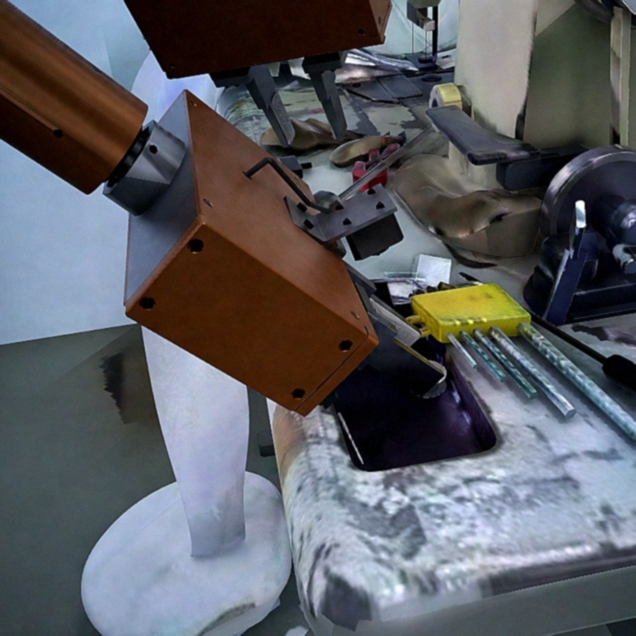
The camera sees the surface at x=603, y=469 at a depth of 319 millimeters.
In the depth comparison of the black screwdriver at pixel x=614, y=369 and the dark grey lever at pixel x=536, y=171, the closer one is the black screwdriver.
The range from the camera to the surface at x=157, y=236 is 267 millimeters.
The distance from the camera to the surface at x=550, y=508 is 304 millimeters.
